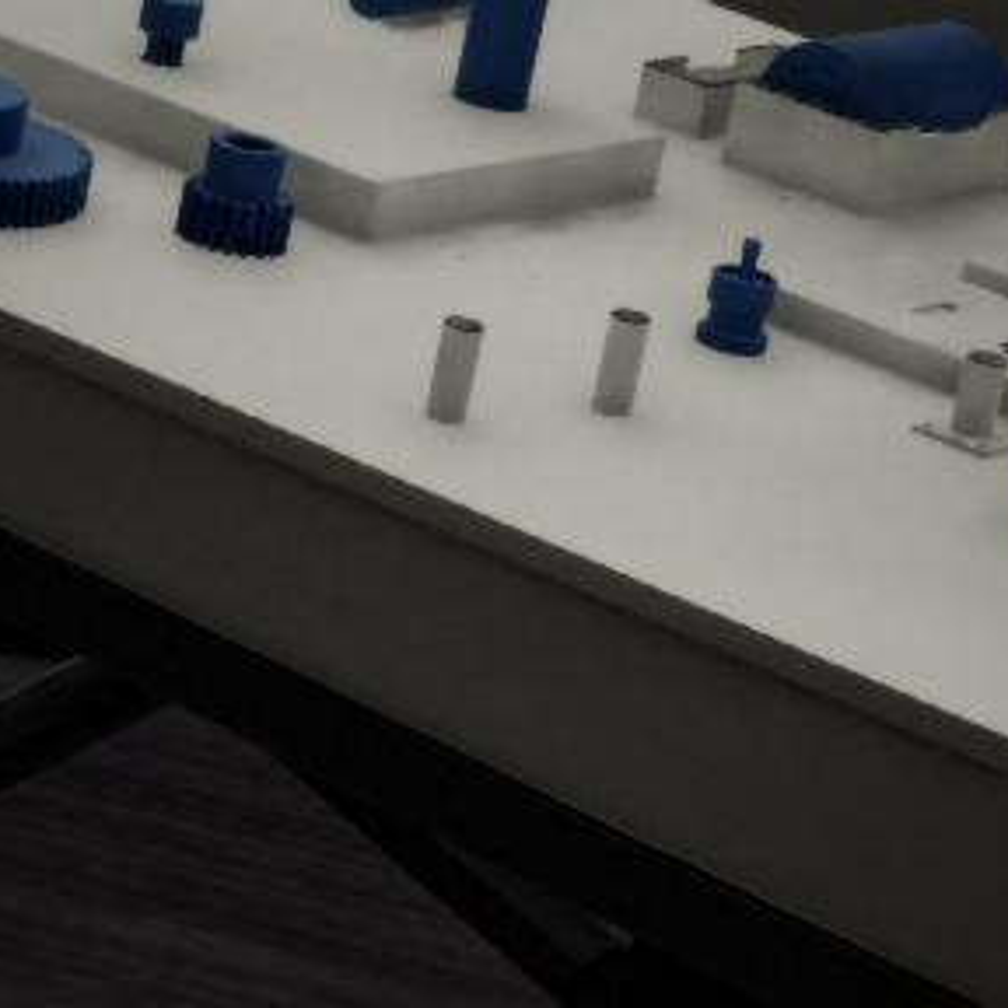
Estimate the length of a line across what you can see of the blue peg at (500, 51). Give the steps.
Actual size ≈ 1.6 cm
Edges: (462, 43), (534, 58)
Apparent size = √((534 − 462)² + (58 − 43)²) = 74 px
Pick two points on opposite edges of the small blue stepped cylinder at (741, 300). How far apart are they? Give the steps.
Actual size ≈ 2.4 cm
Edges: (727, 353), (759, 238)
Apparent size = √((759 − 727)² + (353 − 238)²) = 119 px
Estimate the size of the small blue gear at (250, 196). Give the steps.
Actual size ≈ 2.2 cm
Edges: (182, 184), (293, 204)
Apparent size = √((293 − 182)² + (204 − 184)²) = 113 px
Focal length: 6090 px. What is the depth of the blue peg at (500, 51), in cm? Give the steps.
Depth = focal length × actual size / apparent size = 6090 × 1.6 / 74 = 131.7 cm
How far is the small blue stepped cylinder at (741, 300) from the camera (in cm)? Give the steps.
Depth = focal length × actual size / apparent size = 6090 × 2.4 / 119 = 122.8 cm
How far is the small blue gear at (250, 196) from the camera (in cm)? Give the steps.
Depth = focal length × actual size / apparent size = 6090 × 2.2 / 113 = 118.6 cm
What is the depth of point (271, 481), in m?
1.091
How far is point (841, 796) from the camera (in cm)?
99.5
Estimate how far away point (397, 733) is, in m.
0.985
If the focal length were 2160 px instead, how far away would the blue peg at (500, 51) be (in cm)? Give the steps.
Depth = focal length × actual size / apparent size = 2160 × 1.6 / 74 = 46.7 cm
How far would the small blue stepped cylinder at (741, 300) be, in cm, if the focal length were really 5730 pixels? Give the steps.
Depth = focal length × actual size / apparent size = 5730 × 2.4 / 119 = 115.6 cm
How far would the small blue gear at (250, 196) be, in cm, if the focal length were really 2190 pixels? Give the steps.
Depth = focal length × actual size / apparent size = 2190 × 2.2 / 113 = 42.6 cm
